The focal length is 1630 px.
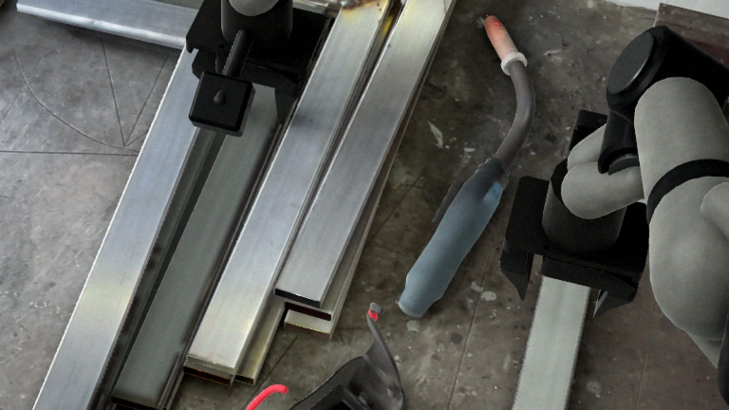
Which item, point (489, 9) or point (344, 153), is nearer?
point (344, 153)

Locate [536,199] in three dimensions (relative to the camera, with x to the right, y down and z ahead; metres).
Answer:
(0.127, -0.004, 1.194)

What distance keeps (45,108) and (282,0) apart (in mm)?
271

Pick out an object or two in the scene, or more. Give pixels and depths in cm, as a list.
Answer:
- blue welding torch (457, 223): 132.5 cm

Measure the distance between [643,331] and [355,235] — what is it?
0.804 feet

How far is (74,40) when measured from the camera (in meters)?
1.473

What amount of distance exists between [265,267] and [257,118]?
0.545 ft

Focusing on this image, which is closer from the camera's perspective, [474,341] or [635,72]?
[635,72]

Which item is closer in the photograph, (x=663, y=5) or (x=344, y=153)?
(x=344, y=153)

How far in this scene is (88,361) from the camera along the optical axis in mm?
1228

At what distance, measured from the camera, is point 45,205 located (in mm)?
1355

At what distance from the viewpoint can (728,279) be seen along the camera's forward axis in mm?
831

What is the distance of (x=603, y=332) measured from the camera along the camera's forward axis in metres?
1.307

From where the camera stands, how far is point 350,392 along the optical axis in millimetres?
1243

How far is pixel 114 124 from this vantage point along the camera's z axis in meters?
1.414

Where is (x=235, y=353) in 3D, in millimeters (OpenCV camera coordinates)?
(-98, 113, 1240)

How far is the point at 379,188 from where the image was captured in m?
1.360

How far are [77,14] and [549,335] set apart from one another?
0.515 meters
